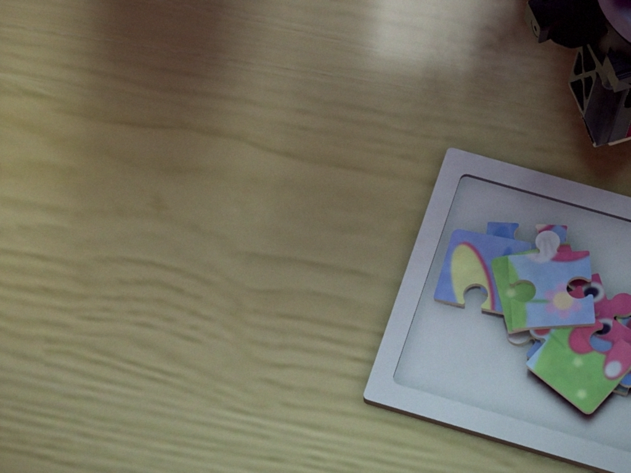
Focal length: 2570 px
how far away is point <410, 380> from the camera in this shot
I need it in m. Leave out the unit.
0.941
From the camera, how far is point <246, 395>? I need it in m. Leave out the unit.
0.942
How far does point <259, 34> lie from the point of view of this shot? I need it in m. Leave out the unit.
1.011
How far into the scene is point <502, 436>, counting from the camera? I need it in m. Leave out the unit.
0.928
